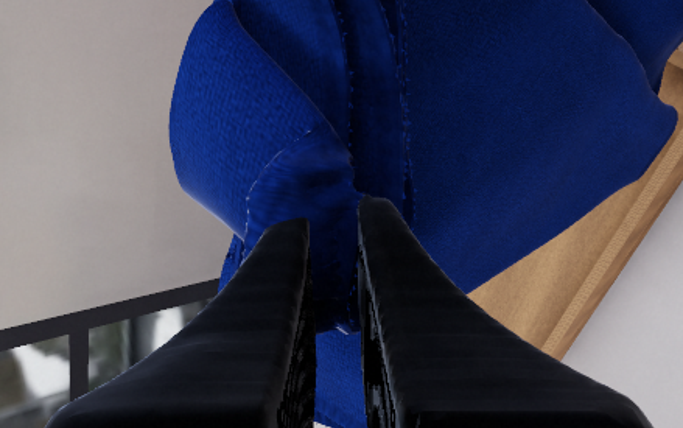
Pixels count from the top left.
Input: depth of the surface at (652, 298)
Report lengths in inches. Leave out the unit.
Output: 16.2
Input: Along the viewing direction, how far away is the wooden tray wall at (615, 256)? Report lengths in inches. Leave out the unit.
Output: 15.8
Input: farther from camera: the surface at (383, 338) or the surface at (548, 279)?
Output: surface at (548, 279)
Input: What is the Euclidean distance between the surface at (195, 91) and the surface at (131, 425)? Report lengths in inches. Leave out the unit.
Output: 3.5
